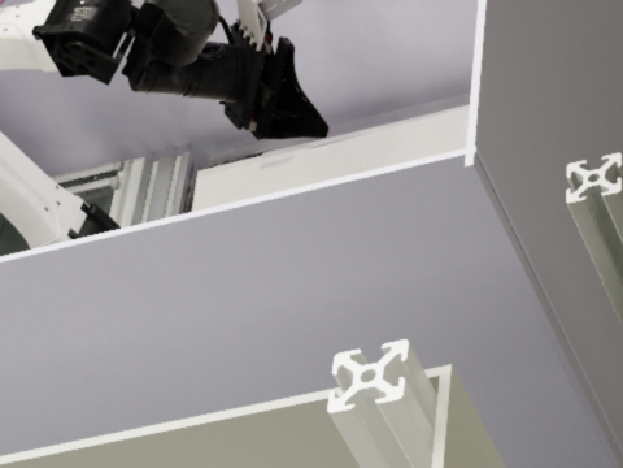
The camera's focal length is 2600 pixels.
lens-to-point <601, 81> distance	1.75 m.
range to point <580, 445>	1.58 m.
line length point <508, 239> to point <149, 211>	1.63 m.
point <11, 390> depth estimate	1.60 m.
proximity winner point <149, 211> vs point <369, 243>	Point <369, 243>.
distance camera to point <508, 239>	1.45 m.
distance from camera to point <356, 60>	2.97 m.
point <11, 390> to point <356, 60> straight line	1.43 m.
